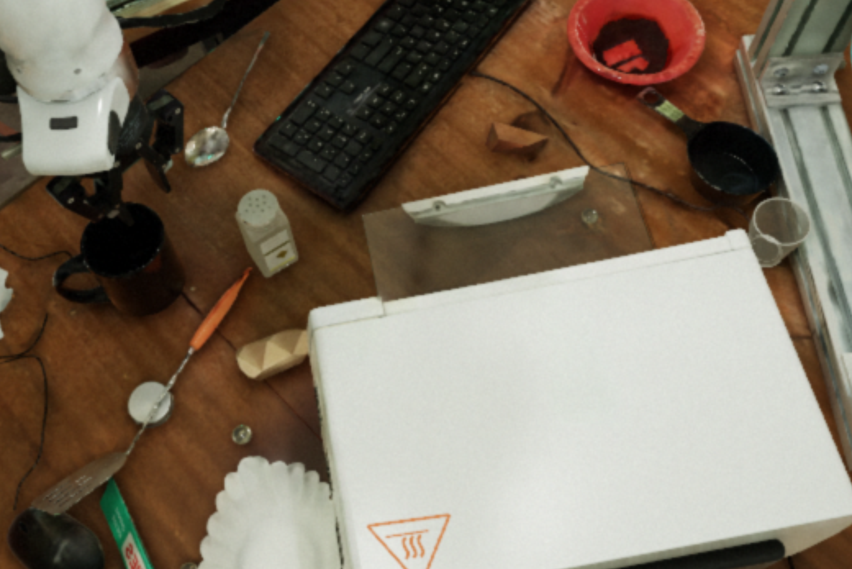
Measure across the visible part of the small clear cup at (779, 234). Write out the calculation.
True size ≈ 5.4 cm
Edge pixels: (757, 206), (793, 250)
Size in the image = √((793 - 757)² + (250 - 206)²) = 57 px
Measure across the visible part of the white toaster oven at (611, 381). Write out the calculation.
True size ≈ 35.1 cm
Edge pixels: (322, 436), (794, 347)
Size in the image = √((794 - 322)² + (436 - 347)²) = 480 px
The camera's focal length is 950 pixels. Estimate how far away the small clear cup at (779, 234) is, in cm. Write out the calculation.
Distance from the camera = focal length × true size / size in the image = 950 × 5.4 / 57 = 90.0 cm
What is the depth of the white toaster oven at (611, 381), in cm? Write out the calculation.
Distance from the camera = focal length × true size / size in the image = 950 × 35.1 / 480 = 69.5 cm
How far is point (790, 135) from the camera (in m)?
0.98
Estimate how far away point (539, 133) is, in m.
1.05
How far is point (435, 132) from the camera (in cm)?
106.4
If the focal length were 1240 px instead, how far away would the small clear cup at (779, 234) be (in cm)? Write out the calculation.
Distance from the camera = focal length × true size / size in the image = 1240 × 5.4 / 57 = 117.5 cm
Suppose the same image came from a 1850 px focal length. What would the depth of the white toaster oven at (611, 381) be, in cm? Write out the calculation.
Distance from the camera = focal length × true size / size in the image = 1850 × 35.1 / 480 = 135.3 cm
